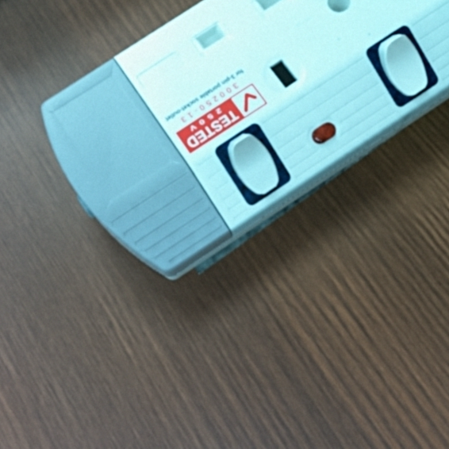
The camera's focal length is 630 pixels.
Lengthwise, the switch located at 248,161 comes in at around 0.018 m.
A gripper closing on the switch located at 248,161 needs an opening of about 0.011 m.
Measured from the camera, the switch located at 248,161 is 0.184 m away.
